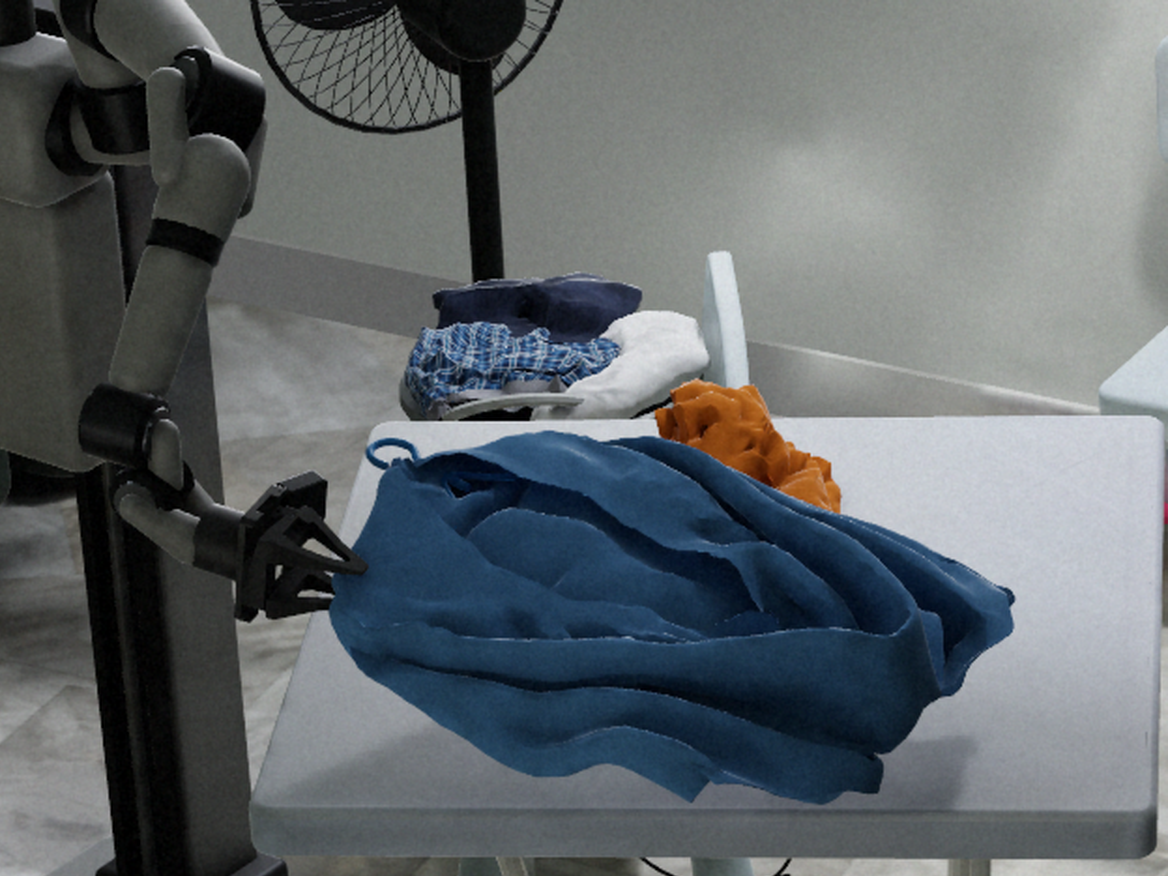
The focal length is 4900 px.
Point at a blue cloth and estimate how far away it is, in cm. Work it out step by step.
Position in the image: (704, 674)
Edges: (370, 511), (907, 735)
Size in the image = √((907 - 370)² + (735 - 511)²) = 582 px
True size ≈ 49.7 cm
Depth = focal length × true size / size in the image = 4900 × 49.7 / 582 = 418.4 cm
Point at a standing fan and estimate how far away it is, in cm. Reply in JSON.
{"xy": [446, 36], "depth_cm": 545.8}
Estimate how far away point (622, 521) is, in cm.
412.9
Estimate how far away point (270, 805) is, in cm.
413.2
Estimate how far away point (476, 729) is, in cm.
393.8
